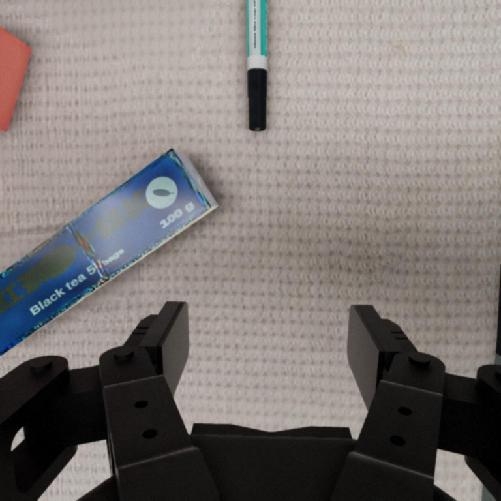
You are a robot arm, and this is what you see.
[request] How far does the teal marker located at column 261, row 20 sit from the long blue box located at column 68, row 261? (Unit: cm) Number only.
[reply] 22.9
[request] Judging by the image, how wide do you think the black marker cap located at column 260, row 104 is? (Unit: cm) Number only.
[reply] 1.5
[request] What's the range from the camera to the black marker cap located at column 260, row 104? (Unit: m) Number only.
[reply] 0.330
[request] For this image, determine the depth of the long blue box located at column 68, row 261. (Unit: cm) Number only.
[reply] 31.2
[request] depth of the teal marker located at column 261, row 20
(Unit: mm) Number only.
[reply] 323
